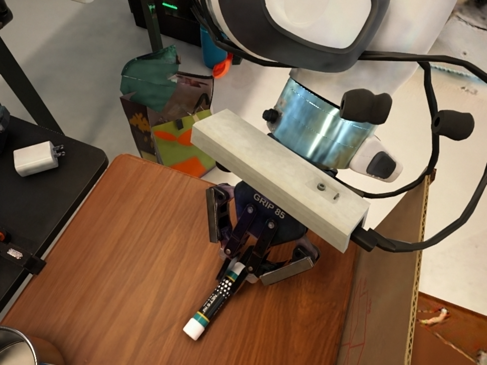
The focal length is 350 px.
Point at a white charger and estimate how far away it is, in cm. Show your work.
Position in the image: (44, 161)
Edges: (36, 144), (43, 170)
Apparent size = sqrt((43 - 36)^2 + (170 - 144)^2) = 27 px
True size: about 3.9 cm
Depth = focal length * true size / apparent size = 350 * 3.9 / 27 = 50.6 cm
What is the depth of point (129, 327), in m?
0.37
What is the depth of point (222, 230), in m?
0.37
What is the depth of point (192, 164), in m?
1.25
